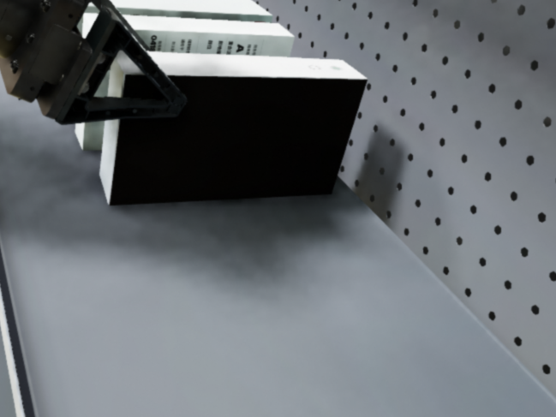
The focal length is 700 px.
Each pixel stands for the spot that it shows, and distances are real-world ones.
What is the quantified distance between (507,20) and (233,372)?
0.27 meters

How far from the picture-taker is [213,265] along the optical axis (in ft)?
1.42

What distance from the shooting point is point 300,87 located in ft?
1.57

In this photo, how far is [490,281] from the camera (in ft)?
1.51

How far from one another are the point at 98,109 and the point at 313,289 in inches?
6.65

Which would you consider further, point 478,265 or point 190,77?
point 478,265

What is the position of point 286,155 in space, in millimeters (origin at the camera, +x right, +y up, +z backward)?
(6, 38, -506)

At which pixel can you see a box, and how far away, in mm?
(252, 145), 488 mm

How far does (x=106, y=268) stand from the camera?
409 mm

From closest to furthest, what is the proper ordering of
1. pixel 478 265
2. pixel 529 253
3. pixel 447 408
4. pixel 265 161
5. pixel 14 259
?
1. pixel 447 408
2. pixel 14 259
3. pixel 529 253
4. pixel 478 265
5. pixel 265 161

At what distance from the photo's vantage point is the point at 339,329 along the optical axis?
40.4 centimetres

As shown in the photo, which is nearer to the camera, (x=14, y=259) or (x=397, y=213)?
(x=14, y=259)

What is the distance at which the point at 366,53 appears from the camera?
0.58m

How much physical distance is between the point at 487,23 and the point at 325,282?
19.6 centimetres

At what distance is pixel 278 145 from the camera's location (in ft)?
1.63

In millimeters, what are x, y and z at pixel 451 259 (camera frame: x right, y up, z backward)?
(121, -36, -491)

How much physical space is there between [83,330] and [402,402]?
6.71 inches

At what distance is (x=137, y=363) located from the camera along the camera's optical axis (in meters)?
0.35
